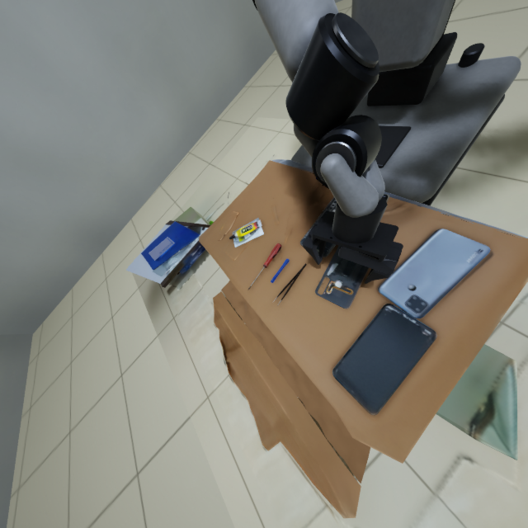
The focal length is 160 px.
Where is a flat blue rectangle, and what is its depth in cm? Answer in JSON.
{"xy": [182, 234], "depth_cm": 83.0}
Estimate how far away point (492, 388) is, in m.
0.310
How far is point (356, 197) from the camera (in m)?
0.174
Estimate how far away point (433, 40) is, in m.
0.332
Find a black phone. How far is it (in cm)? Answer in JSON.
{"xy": [370, 377], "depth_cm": 26.4}
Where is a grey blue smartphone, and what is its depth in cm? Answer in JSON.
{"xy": [452, 248], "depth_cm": 27.9}
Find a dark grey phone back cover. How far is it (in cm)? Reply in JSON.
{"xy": [347, 277], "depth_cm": 33.6}
